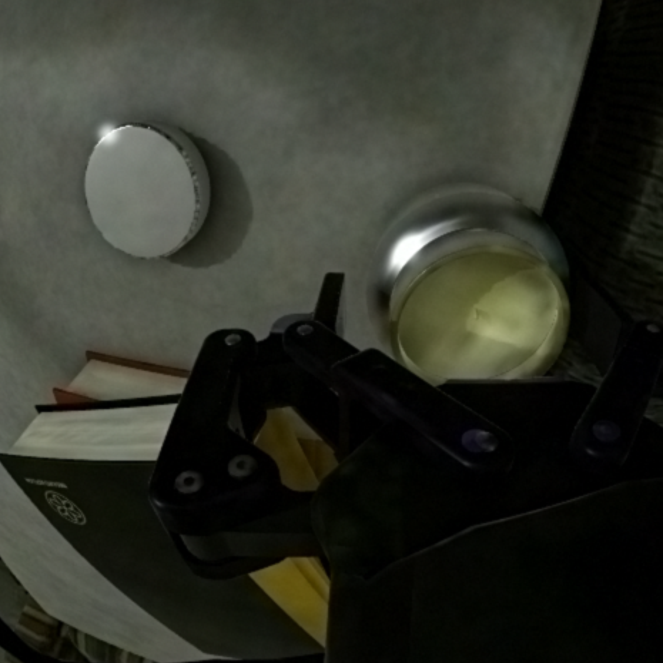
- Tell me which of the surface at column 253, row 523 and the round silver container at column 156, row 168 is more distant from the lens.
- The round silver container at column 156, row 168 lies farther out.
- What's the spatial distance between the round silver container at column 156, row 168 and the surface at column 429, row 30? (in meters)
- That's roughly 0.128 meters.
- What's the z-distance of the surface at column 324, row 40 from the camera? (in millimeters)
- It's roughly 149 millimeters from the lens.
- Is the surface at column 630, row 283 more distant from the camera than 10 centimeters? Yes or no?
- Yes.
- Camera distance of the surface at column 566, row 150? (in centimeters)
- It's about 29.7 centimeters away.
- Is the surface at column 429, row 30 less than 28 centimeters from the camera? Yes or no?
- Yes.
